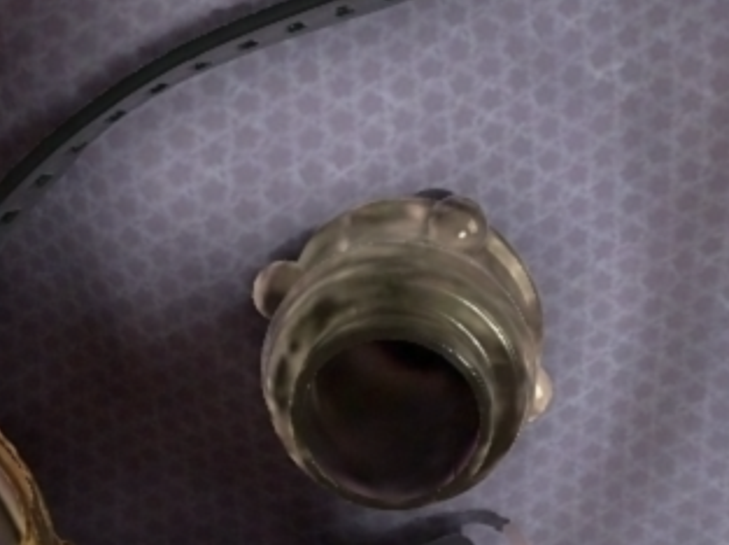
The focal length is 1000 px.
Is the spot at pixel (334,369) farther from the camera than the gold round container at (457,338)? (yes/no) Yes
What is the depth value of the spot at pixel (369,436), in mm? About 156 millimetres.
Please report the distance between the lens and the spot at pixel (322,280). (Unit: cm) That's 14.2 centimetres.
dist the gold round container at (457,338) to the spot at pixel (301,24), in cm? About 5.3 centimetres.
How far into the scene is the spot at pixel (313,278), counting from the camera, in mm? Estimated at 144 millimetres.
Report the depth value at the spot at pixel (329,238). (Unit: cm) 16.0 centimetres.
